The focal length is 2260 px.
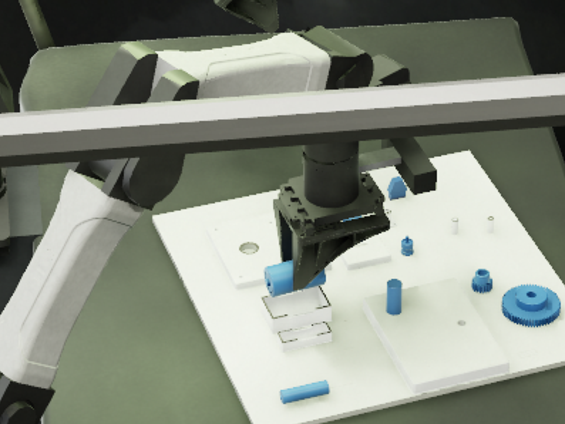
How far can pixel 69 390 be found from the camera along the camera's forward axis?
2.308 m

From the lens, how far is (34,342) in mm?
2074

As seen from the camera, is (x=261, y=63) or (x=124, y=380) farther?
(x=124, y=380)

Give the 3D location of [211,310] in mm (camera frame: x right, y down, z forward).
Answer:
(-76, 105, 2398)

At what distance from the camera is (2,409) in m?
2.075

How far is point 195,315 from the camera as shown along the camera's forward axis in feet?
7.885

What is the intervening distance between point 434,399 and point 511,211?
326 millimetres

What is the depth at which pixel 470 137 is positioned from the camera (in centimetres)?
266.3

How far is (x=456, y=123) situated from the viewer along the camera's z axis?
2.741 feet

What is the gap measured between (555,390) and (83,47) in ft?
2.767

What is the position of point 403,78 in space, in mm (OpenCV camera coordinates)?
(122, -134, 2280)

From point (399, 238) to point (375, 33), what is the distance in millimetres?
431

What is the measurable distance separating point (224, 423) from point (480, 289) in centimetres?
33.3

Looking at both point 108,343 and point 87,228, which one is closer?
point 87,228

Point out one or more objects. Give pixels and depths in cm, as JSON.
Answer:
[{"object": "large blue cylinder", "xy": [281, 281], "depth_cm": 233.8}, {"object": "thin blue cylinder", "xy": [323, 389], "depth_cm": 227.7}, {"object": "large blue gear", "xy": [530, 303], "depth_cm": 236.8}]

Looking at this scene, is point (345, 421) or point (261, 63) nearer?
point (261, 63)

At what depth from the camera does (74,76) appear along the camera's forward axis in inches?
109.52

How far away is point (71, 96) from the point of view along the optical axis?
2.746 metres
